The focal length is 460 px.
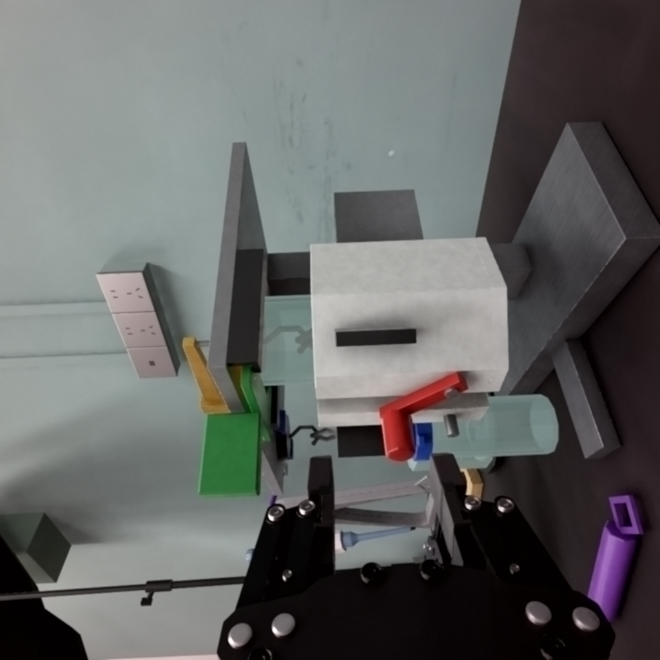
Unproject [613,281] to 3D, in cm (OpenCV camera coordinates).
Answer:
(16.0, -2.7, 26.3)

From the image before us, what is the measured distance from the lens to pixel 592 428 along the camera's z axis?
28.6cm

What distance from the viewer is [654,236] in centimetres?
23.3

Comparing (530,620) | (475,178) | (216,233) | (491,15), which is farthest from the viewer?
(216,233)

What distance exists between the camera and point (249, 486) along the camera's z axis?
0.201 m

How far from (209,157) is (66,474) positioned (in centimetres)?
95.1

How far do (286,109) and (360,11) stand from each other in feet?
0.498

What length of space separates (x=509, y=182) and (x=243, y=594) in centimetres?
41.3

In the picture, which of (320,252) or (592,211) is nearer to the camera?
(320,252)

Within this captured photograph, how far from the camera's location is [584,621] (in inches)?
4.16

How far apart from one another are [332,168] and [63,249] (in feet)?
1.563

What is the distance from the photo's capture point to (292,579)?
0.125 m

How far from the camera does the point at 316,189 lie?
2.412ft

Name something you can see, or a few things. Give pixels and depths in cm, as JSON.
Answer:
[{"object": "grey stand", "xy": [393, 334], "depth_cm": 17.1}]

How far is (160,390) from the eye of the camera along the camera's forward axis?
1.017 meters

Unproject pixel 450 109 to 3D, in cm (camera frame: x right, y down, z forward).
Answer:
(17.3, -31.5, 66.6)

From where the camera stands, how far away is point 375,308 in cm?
19.6

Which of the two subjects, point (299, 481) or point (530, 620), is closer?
point (530, 620)
